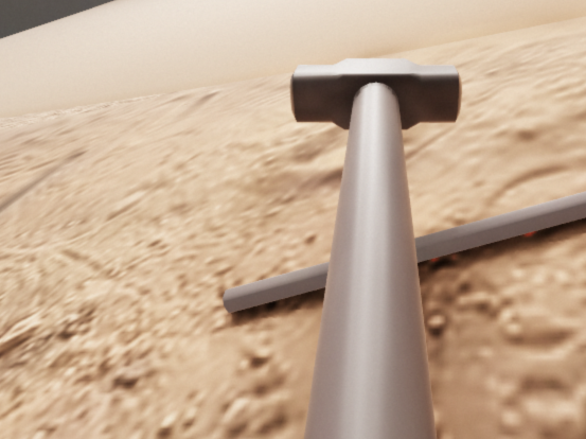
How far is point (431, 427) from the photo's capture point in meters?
0.07

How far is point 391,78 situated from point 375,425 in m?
0.14

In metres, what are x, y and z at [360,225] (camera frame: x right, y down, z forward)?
(0.016, 0.001, 0.104)

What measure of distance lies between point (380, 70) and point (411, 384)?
14.2 cm

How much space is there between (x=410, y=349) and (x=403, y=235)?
0.099 feet

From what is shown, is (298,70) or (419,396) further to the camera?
(298,70)

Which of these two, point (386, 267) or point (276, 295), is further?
point (276, 295)

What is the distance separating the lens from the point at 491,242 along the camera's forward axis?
7.16 inches

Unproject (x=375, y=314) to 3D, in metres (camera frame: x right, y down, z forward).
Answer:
(0.015, 0.016, 0.083)

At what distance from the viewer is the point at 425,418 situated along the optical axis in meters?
0.07

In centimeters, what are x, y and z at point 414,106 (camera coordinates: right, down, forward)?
(5.3, -4.8, 18.6)

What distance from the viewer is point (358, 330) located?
8.1cm

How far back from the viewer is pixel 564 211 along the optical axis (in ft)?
0.55

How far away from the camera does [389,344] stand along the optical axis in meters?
0.08

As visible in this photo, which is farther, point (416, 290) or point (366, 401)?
point (416, 290)

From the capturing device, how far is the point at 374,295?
3.41 inches

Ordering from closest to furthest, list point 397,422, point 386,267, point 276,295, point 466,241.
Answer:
point 397,422 → point 386,267 → point 466,241 → point 276,295

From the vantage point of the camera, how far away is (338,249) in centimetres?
10.3

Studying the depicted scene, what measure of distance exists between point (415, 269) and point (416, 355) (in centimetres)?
2.3

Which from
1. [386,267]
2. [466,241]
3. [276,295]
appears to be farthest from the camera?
[276,295]

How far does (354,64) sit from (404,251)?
122 millimetres

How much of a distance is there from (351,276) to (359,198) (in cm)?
2.7

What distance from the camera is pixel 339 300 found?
89mm
